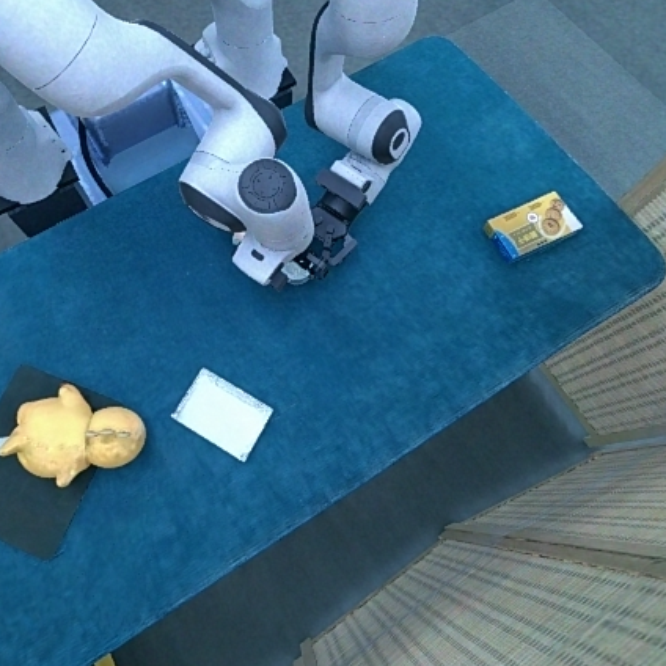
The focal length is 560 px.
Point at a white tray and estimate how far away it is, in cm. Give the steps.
Location: (225, 428)
Endpoints: (187, 391), (258, 436)
Apparent span = √((258 − 187)² + (436 − 391)²) = 84 px
True span ≈ 14.4 cm
Distance from the camera = focal length × true span ÷ apparent span = 560 × 14.4 ÷ 84 = 96.0 cm
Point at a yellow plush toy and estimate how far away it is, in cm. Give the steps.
Location: (63, 431)
Endpoints: (19, 410), (124, 463)
Apparent span = √((124 − 19)² + (463 − 410)²) = 118 px
True span ≈ 19.1 cm
Distance from the camera = focal length × true span ÷ apparent span = 560 × 19.1 ÷ 118 = 90.6 cm
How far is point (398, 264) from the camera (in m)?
1.049
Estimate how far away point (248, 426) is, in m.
0.939
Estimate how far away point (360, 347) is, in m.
0.989
